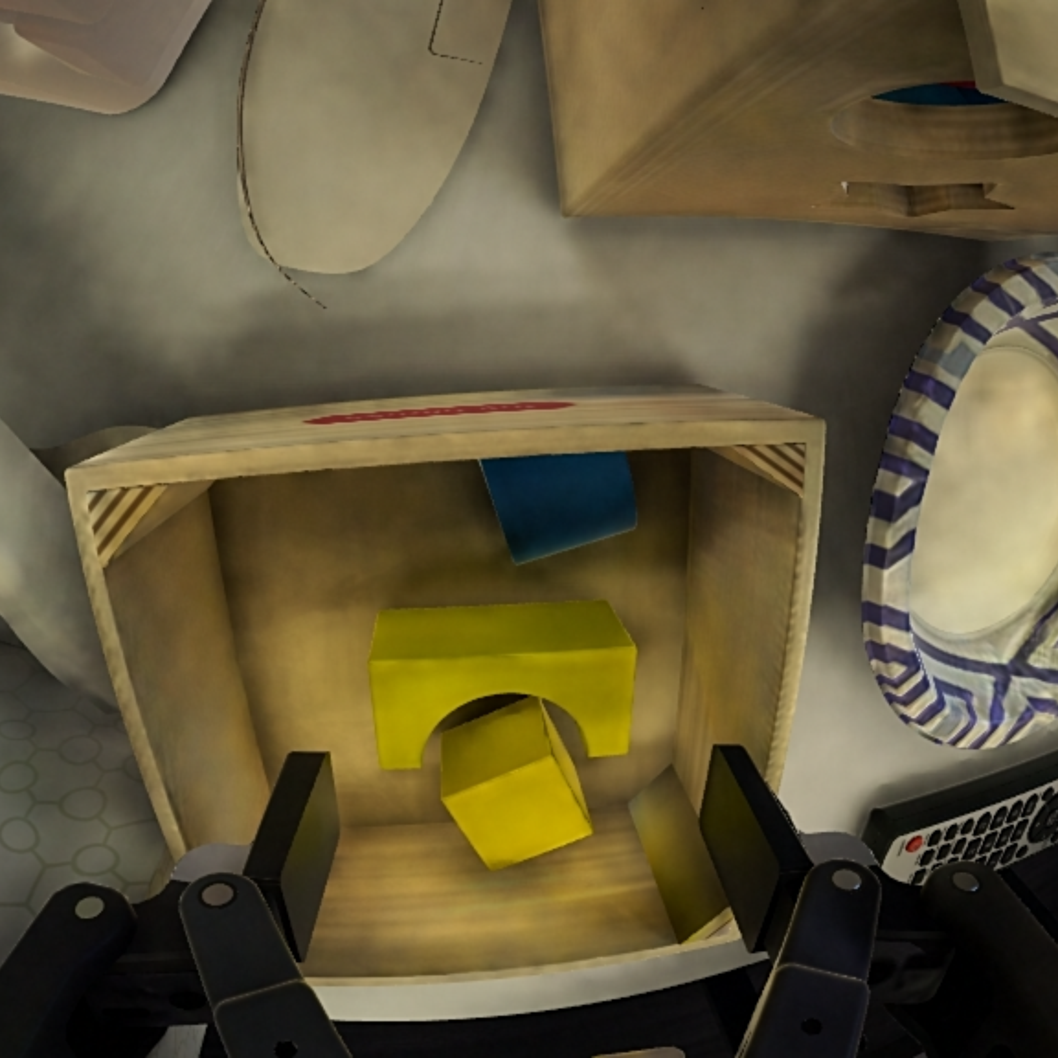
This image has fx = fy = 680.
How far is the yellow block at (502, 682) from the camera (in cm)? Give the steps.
Physical span ≈ 5.9 cm
Edges: (371, 691), (635, 674)
Span in pixels = sqrt((635 - 371)^2 + (691 - 674)^2) = 265 px
Depth = focal length * physical span / span in pixels = 680 * 5.9 / 265 = 15.1 cm
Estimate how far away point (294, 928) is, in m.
0.089
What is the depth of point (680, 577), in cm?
17.6
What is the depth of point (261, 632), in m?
0.172
